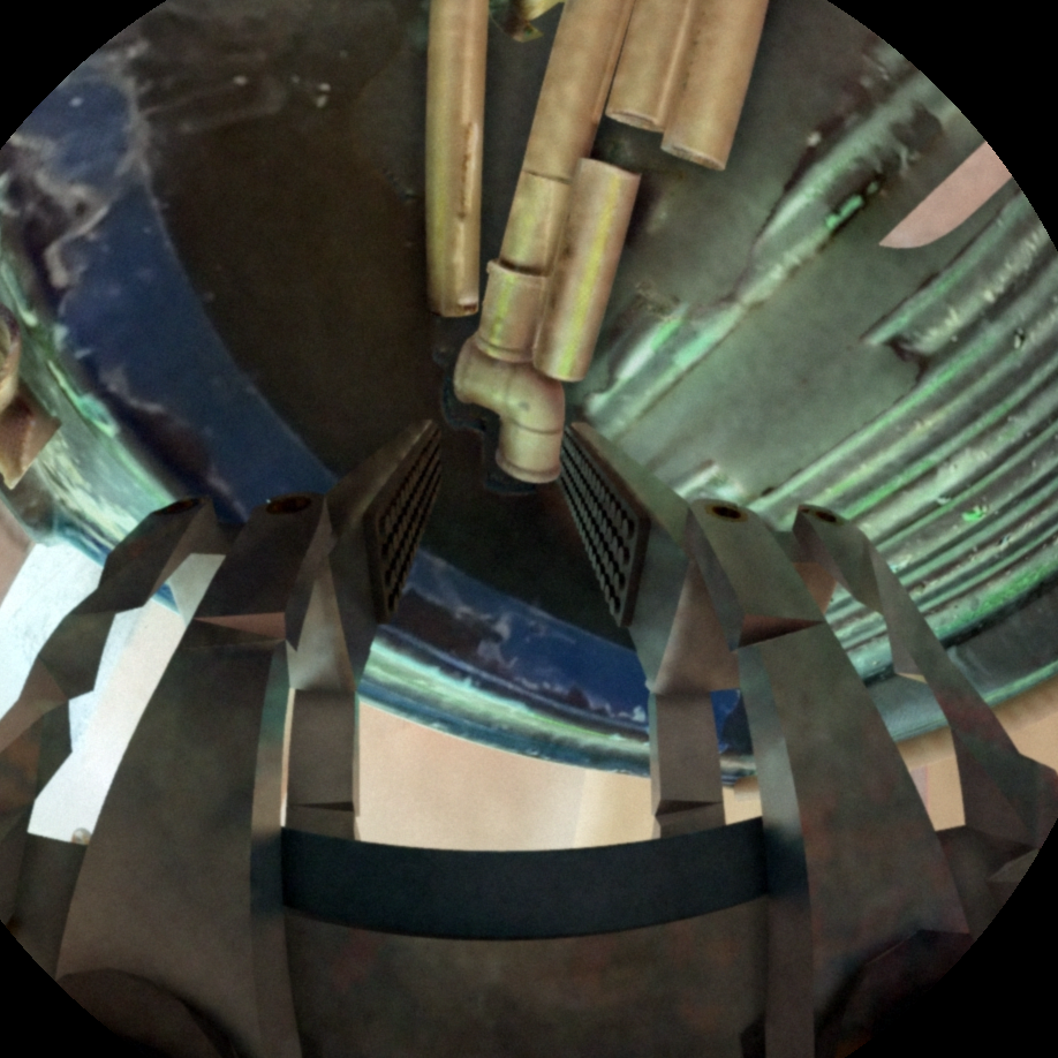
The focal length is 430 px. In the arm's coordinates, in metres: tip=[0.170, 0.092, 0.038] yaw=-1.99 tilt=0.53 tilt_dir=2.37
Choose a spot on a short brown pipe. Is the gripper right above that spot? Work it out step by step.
Short brown pipe: at (586, 239)
Spot straight below the gripper: (519, 393)
Gap right in the image ≈ 0.016 m
Gap up in the image ≈ 0.059 m
Image right, in the arm's axes = (cos(yaw), sin(yaw)) = (cos(-1.99), sin(-1.99)) = (-0.407, -0.913)
Image up, in the arm's axes = (-sin(yaw), cos(yaw)) = (0.913, -0.407)
Move = gap right * image right + gap up * image up = 0.016 * (-0.407, -0.913) + 0.059 * (0.913, -0.407) = (0.047, -0.039) m
Goal = tip + move = (0.170, 0.092) + (0.047, -0.039) = (0.217, 0.053) m
Distance to move = sqrt(0.047^2 + (-0.039)^2) = 0.061 m
Lined up (within 0.02 m)? 0.061 >= 0.02, so no
